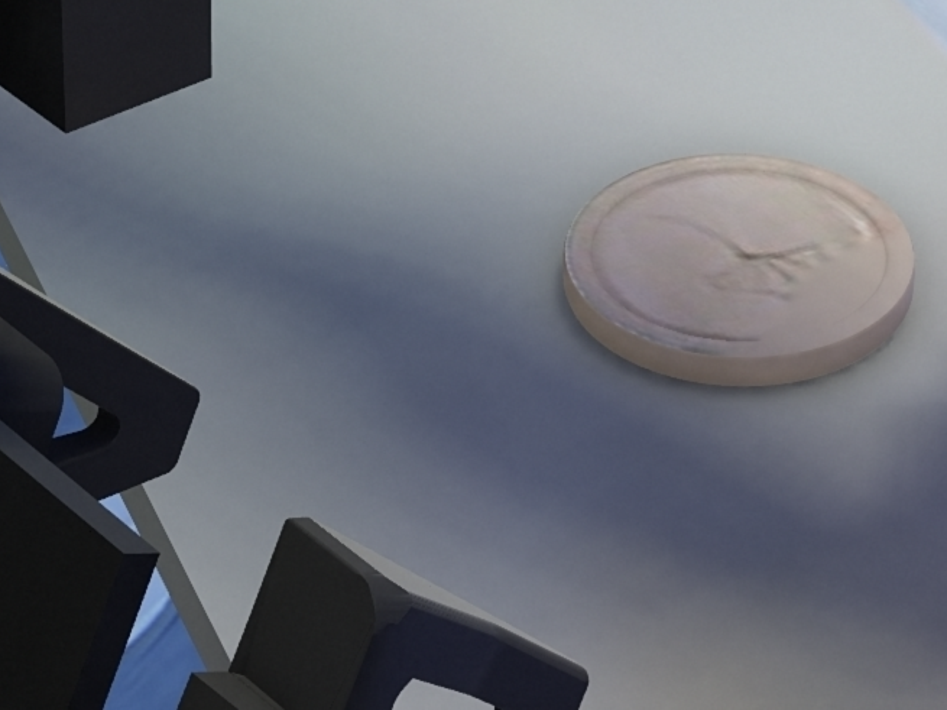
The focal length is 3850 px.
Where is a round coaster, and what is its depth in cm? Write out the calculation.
Location: (745, 242)
Opposite edges: (563, 269), (915, 269)
Apparent span = 915 - 563 = 352 px
True span ≈ 7.8 cm
Depth = focal length * true span / apparent span = 3850 * 7.8 / 352 = 85.3 cm
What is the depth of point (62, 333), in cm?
57.6
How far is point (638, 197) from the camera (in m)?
0.884
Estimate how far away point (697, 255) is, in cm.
86.6
